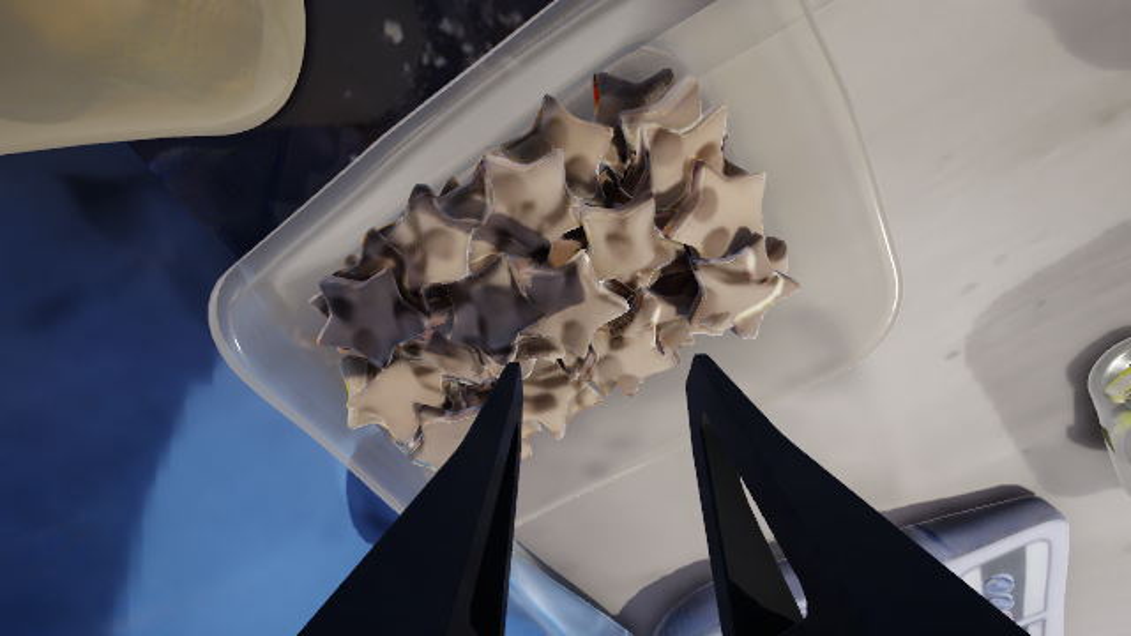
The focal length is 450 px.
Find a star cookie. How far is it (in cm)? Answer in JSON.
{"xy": [550, 292], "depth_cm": 14.5}
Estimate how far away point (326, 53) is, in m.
0.16
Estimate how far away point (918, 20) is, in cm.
14.2
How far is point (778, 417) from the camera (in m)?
0.21
